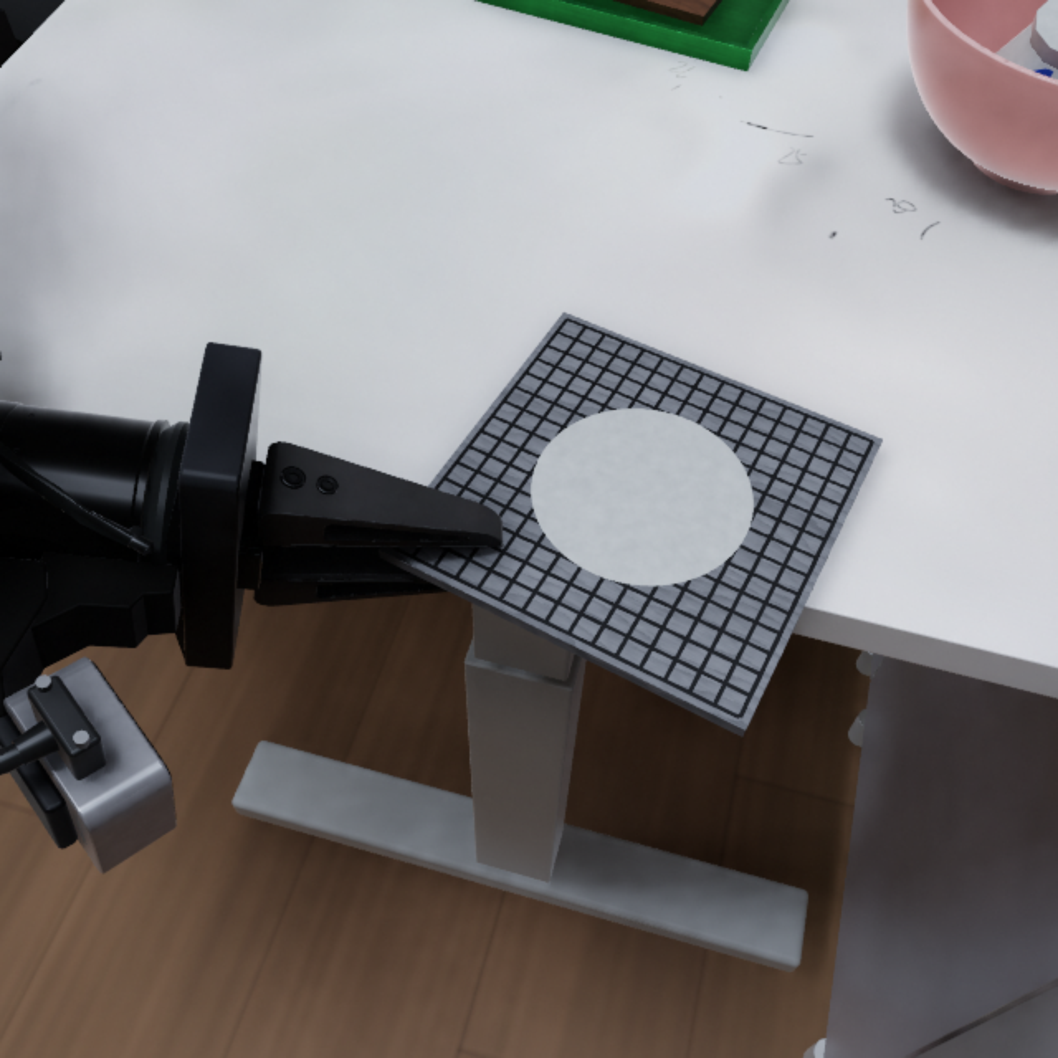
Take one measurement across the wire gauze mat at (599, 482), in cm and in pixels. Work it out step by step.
Real size ≈ 12.5 cm
Edge pixels: (478, 422), (813, 588)
Size in pixels = √((813 - 478)² + (588 - 422)²) = 374 px
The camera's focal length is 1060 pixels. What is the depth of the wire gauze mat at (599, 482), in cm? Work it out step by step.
Distance = focal length × real size / size in pixels = 1060 × 12.5 / 374 = 35.4 cm
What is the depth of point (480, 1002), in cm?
93.1
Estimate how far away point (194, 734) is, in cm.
107.1
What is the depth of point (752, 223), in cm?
44.3
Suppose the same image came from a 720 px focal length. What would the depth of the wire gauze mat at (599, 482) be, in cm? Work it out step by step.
Distance = focal length × real size / size in pixels = 720 × 12.5 / 374 = 24.1 cm
